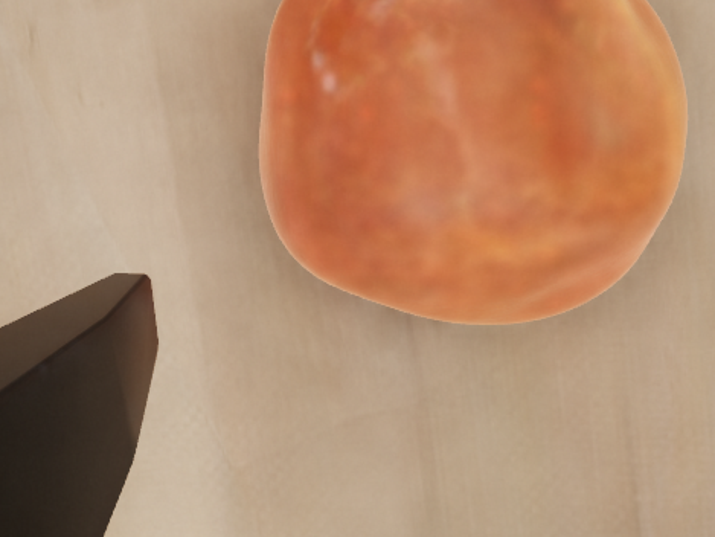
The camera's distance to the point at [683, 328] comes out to 21 cm.
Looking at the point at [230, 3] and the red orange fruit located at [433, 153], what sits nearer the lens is the red orange fruit located at [433, 153].
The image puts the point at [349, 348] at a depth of 21 cm.
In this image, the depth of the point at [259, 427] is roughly 22 cm.
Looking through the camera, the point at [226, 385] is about 21 cm away.
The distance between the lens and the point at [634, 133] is 14 cm.
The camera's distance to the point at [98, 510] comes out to 10 cm.
